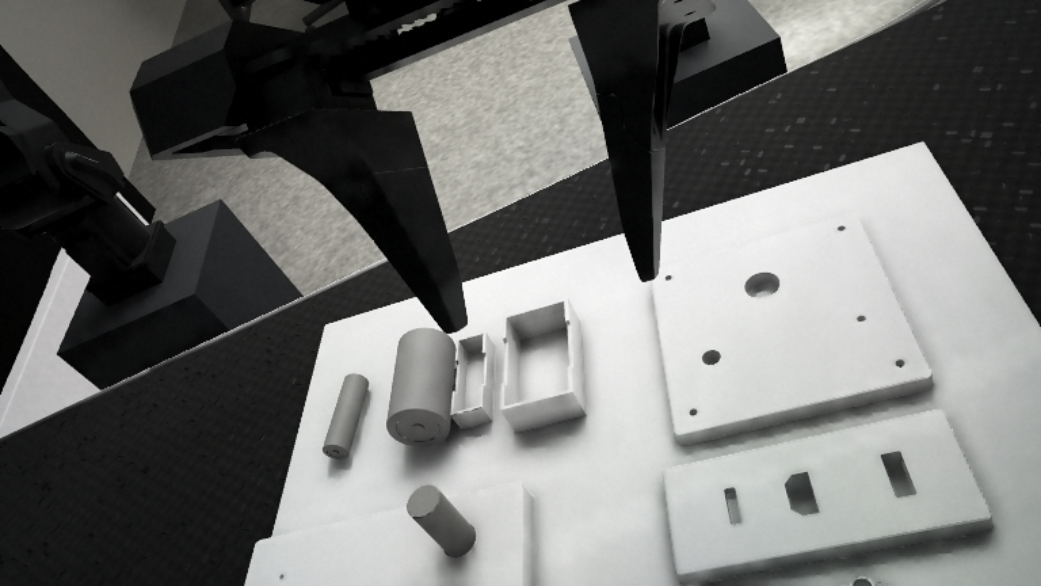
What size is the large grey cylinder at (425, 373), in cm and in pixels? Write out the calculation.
Actual size ≈ 6.5 cm
Endpoints: (415, 446), (432, 328)
Size in pixels = √((432 - 415)² + (446 - 328)²) = 119 px
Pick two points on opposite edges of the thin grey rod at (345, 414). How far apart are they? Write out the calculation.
Actual size ≈ 5.1 cm
Endpoints: (334, 458), (357, 374)
Size in pixels = √((357 - 334)² + (458 - 374)²) = 87 px
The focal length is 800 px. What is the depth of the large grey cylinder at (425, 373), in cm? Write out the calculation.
Depth = focal length · actual size / size in pixels = 800 · 6.5 / 119 = 43.7 cm
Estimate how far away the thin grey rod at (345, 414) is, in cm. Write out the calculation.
Depth = focal length · actual size / size in pixels = 800 · 5.1 / 87 = 46.9 cm
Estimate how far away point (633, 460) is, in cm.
37.2
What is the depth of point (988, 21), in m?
0.492
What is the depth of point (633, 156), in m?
0.202
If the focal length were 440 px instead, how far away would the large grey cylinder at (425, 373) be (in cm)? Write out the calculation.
Depth = focal length · actual size / size in pixels = 440 · 6.5 / 119 = 24.0 cm
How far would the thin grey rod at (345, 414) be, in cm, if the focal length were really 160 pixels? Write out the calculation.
Depth = focal length · actual size / size in pixels = 160 · 5.1 / 87 = 9.4 cm
